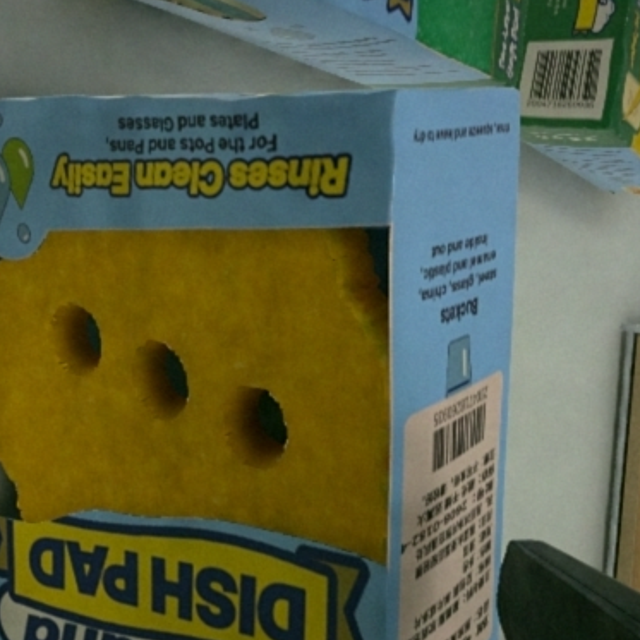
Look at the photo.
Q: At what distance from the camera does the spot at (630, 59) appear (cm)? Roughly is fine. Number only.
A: 36
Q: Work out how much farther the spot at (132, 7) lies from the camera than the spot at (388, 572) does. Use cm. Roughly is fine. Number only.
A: 8
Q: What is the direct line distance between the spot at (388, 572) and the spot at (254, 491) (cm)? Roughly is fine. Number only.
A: 3
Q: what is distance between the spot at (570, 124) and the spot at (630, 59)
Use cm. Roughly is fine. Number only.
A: 3
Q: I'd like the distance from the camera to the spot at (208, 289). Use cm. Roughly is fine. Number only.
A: 17
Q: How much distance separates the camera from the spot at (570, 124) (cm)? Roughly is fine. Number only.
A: 36
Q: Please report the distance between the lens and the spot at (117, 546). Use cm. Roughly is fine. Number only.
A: 19
